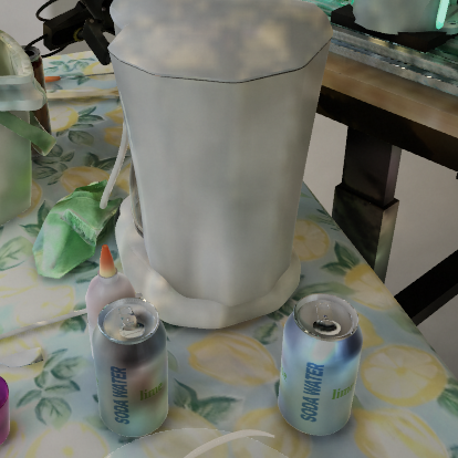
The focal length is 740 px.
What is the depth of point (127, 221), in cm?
86.1
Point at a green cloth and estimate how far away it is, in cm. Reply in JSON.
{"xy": [55, 247], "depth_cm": 88.4}
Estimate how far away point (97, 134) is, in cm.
113.2
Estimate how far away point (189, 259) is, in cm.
73.5
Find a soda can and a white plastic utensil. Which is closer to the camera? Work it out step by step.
Soda can: pixel (315, 334), depth ≈ 60.4 cm
White plastic utensil: pixel (27, 356), depth ≈ 75.9 cm
Compare the depths: 60.4 < 75.9
Closer to the camera: soda can
